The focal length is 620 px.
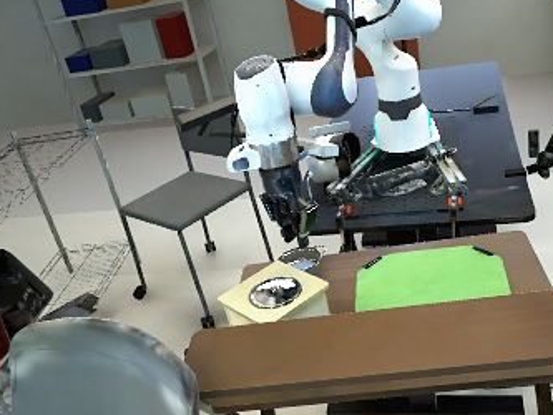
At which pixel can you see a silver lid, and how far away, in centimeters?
[283, 291], 110.8 centimeters

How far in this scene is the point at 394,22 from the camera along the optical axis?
4.898ft

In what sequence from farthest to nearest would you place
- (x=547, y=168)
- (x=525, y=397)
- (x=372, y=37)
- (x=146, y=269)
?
(x=146, y=269) > (x=525, y=397) > (x=372, y=37) > (x=547, y=168)

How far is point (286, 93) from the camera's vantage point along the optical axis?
106.9 cm

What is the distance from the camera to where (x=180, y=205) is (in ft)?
8.187

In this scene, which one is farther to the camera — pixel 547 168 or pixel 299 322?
pixel 547 168

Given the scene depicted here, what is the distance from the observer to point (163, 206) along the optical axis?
8.247 feet

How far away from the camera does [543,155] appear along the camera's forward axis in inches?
55.62

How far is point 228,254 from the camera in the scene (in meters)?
3.005

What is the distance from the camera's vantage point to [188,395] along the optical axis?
82.3 cm

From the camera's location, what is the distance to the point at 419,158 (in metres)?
1.717

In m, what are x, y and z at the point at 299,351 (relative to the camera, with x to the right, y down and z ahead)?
(0.035, 0.217, 0.934)

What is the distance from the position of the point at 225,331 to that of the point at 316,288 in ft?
0.612

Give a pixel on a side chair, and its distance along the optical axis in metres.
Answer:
(180, 211), 2.437 metres

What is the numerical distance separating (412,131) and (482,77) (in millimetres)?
789

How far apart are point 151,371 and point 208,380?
0.276 ft

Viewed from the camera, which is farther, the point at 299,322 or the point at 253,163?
the point at 253,163

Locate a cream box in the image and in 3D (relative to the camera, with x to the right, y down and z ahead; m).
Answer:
[309,292], at (0.059, 0.151, 1.093)

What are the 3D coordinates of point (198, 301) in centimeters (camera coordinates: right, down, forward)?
(-33.4, 40.4, 268.5)

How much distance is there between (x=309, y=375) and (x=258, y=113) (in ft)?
1.433
